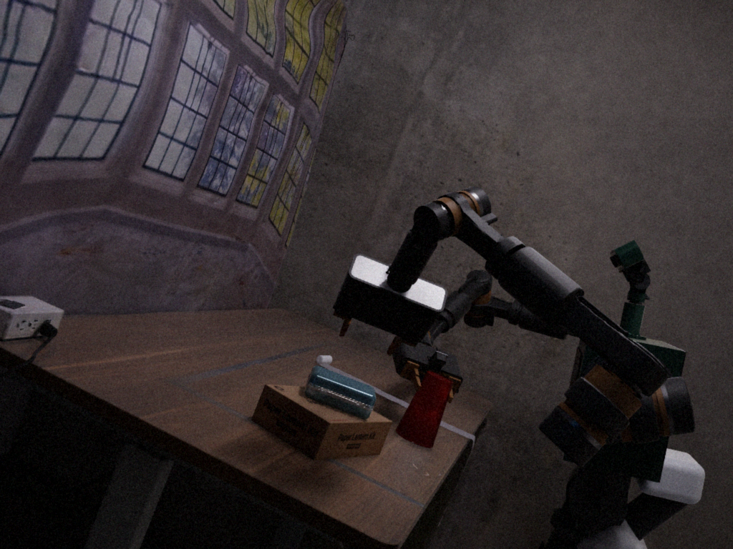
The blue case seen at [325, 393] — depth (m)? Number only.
1.34
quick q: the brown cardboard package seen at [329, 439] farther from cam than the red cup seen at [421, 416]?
Nope
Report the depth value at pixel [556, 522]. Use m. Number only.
1.61
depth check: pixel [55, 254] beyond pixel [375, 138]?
Nope
